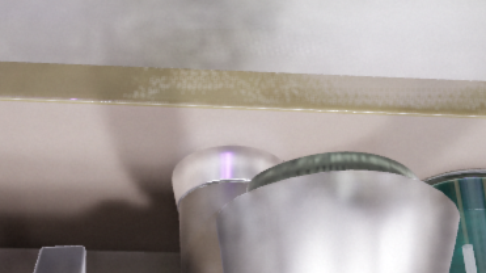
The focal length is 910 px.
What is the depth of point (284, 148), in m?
0.420
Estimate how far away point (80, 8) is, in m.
0.431
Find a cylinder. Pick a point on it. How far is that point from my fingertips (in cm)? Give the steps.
Where the fingertips would meet: pixel (319, 270), depth ≈ 17.3 cm
Cylinder: pixel (206, 171), depth ≈ 41.4 cm
Forward = object depth − fingertip depth = 41.4 − 17.3 = 24.1 cm
Right of the fingertips ≈ -2.8 cm
Down from the fingertips ≈ -2.4 cm
Straight-line distance = √(forward² + right² + down²) = √(24.1² + (-2.8)² + (-2.4)²) = 24.4 cm
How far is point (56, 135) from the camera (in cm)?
40.9
